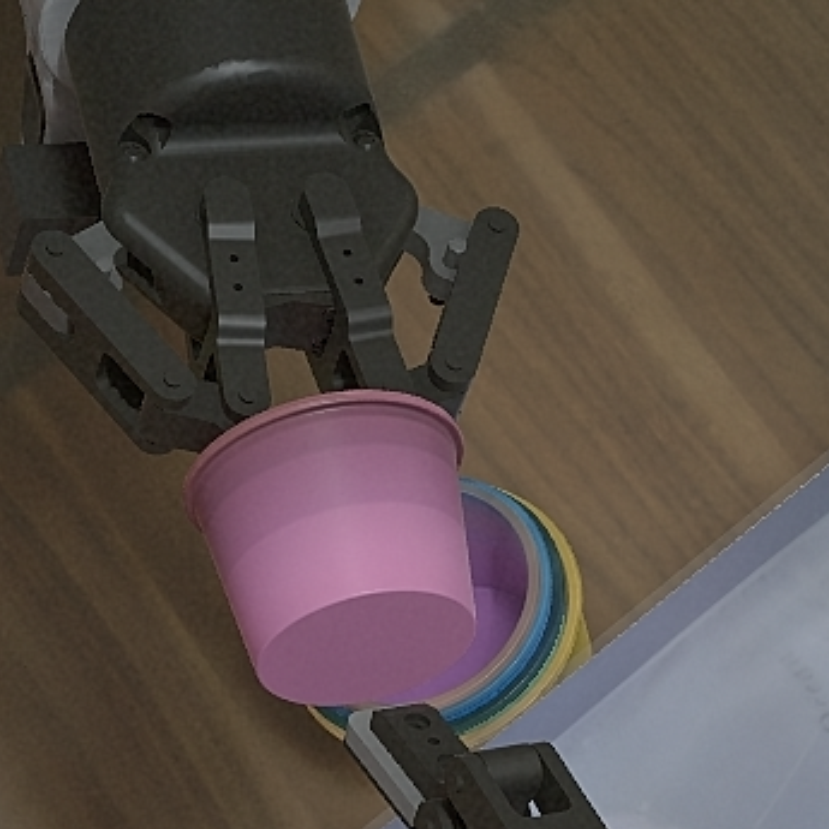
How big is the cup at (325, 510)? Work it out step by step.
Physical size ≈ 8.1 cm
Endpoints: (317, 394), (339, 705)
Size in the image = √((339 - 317)² + (705 - 394)²) = 312 px
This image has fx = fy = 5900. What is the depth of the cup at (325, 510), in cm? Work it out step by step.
Distance = focal length × physical size / size in the image = 5900 × 8.1 / 312 = 153.2 cm
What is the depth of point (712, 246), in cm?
176.7
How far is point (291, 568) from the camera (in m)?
1.436
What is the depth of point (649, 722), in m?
1.660
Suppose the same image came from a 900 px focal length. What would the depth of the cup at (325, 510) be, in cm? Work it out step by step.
Distance = focal length × physical size / size in the image = 900 × 8.1 / 312 = 23.4 cm
